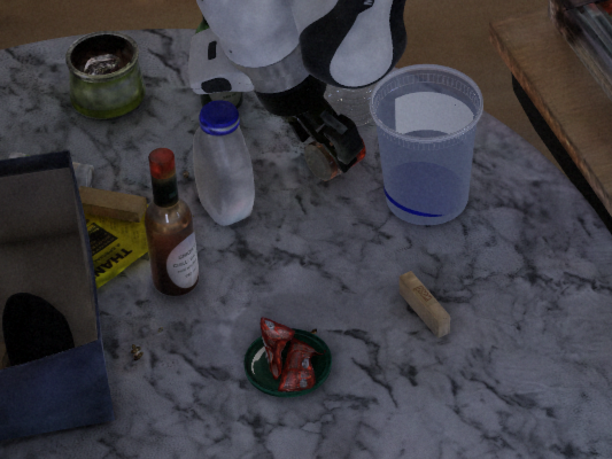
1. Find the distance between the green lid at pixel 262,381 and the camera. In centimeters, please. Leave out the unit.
220
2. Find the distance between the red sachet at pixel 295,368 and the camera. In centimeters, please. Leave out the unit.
220
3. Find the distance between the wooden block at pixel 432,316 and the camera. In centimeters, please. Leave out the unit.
223
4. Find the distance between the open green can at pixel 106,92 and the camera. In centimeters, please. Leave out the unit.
247
